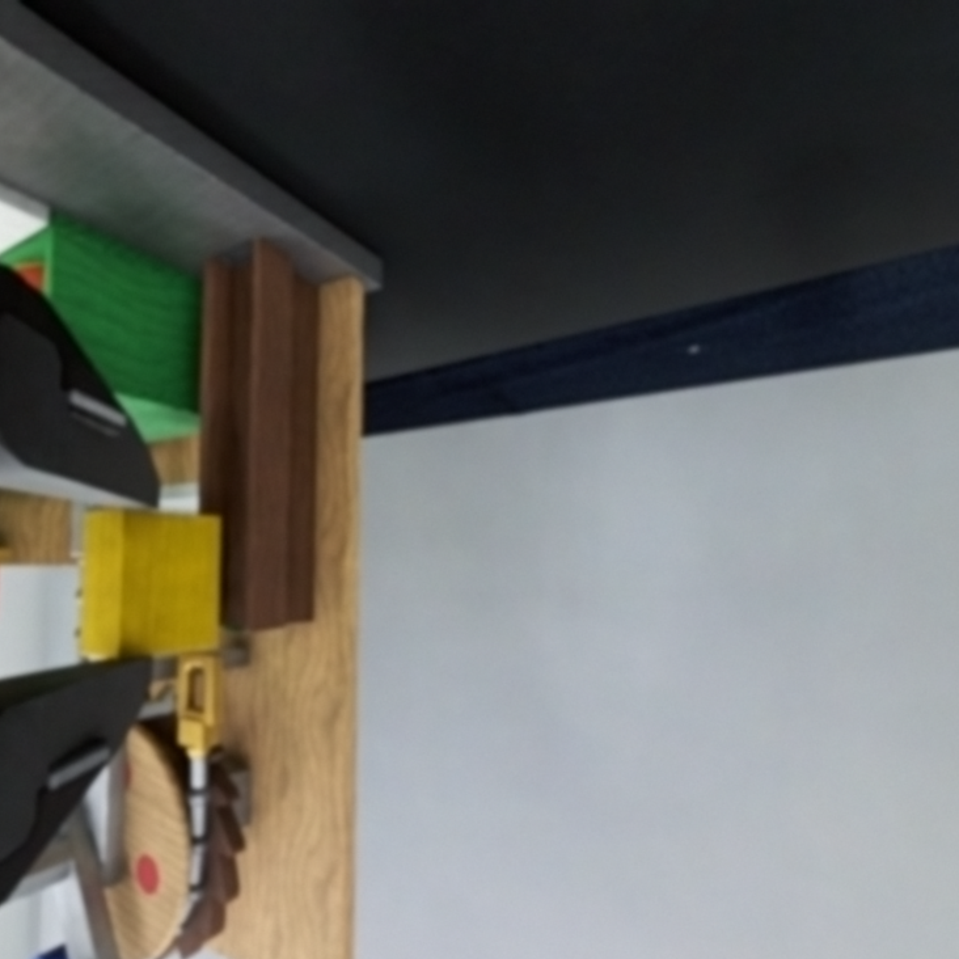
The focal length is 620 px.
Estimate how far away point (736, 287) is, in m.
0.293
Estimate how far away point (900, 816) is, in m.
0.446
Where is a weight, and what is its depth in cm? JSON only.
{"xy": [155, 565], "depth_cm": 18.9}
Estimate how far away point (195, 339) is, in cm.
25.6
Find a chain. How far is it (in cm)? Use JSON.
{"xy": [199, 726], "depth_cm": 20.8}
